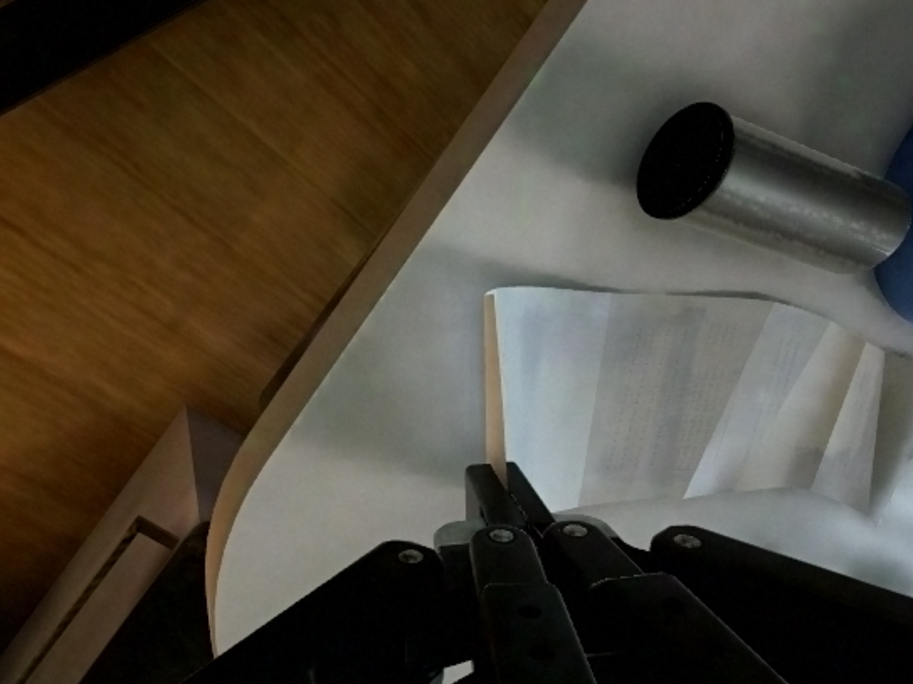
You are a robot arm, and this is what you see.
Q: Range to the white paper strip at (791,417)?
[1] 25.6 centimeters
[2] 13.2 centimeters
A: 1
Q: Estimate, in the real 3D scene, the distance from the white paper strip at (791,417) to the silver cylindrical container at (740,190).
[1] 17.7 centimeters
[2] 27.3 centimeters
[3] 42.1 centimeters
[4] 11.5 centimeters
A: 4
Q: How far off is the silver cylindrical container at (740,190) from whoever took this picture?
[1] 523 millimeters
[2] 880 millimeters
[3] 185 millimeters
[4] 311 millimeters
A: 3
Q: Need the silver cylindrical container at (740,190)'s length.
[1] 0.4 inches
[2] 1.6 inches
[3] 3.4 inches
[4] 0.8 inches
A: 3
